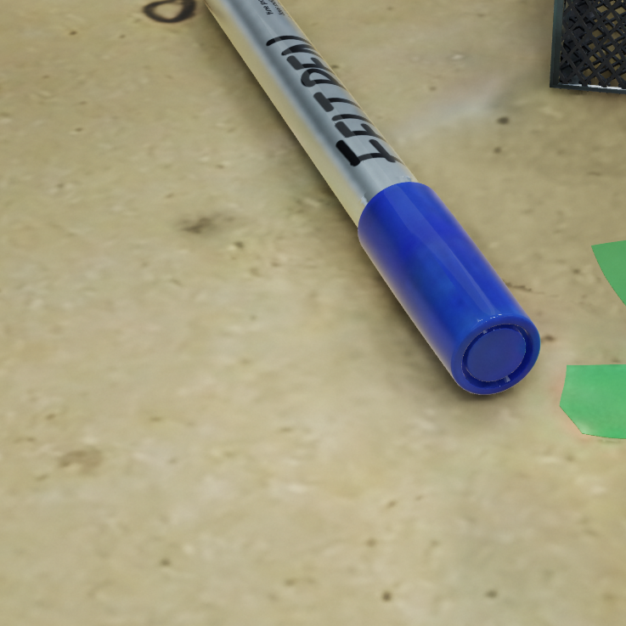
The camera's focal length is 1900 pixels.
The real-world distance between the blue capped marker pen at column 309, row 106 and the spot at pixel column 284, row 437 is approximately 3.4in.
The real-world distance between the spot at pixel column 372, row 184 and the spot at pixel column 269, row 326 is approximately 1.3in.
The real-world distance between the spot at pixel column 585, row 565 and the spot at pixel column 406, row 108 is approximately 5.5in.
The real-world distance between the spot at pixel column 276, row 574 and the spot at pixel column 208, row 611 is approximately 0.5in.
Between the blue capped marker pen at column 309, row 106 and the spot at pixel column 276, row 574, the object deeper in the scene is the blue capped marker pen at column 309, row 106.
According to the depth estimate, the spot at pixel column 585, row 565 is 11.2in from the camera.
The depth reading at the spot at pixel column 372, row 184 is 13.6in.
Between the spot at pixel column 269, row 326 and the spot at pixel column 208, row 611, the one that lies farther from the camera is the spot at pixel column 269, row 326.
